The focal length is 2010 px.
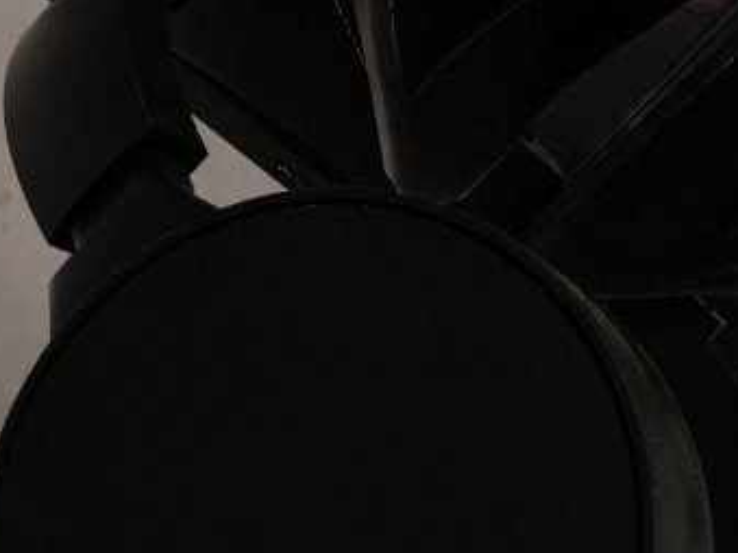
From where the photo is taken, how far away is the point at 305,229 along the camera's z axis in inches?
8.07

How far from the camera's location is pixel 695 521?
7.86 inches

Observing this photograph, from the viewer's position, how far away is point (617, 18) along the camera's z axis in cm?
28.2

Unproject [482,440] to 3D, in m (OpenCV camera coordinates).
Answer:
(0.011, 0.016, 0.192)

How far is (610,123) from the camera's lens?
0.768 m

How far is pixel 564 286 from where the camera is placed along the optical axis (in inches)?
7.64

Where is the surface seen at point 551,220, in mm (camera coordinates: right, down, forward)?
(31, -9, 340)

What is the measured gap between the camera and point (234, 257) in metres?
0.207

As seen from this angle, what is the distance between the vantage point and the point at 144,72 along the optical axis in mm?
233

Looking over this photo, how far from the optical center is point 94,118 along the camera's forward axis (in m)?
0.231

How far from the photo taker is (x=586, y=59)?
0.286 m
